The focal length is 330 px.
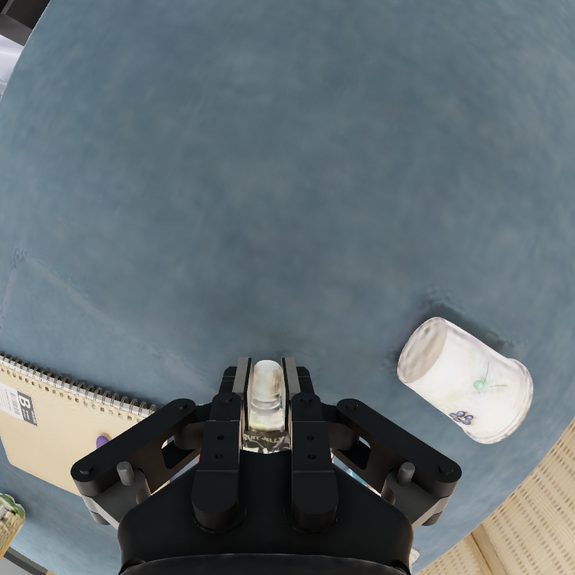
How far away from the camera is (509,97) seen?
0.19m

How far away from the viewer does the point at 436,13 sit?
0.569 ft

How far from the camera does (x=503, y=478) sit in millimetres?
301

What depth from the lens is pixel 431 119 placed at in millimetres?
197

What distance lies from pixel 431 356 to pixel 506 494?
327 mm

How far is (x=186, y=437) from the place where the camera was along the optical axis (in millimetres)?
119

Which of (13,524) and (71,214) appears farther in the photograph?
(13,524)

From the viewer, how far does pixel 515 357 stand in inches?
9.92

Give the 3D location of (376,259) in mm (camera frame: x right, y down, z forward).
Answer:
(62, -20, 222)

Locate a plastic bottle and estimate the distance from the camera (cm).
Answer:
[7,519], 24.8 cm

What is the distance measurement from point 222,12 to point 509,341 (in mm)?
350

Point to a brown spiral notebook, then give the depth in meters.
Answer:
[59, 413], 0.228 meters

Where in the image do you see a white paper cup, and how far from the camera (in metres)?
[431,358], 0.202 metres

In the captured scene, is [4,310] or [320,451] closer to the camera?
[320,451]

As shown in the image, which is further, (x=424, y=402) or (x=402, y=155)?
(x=424, y=402)

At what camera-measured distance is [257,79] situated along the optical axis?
7.35 inches

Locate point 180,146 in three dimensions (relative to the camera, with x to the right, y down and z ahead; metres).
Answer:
(-0.070, -0.094, 0.196)

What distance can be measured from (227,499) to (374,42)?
0.26 metres

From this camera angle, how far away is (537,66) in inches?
7.20

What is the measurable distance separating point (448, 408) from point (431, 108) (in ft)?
0.69
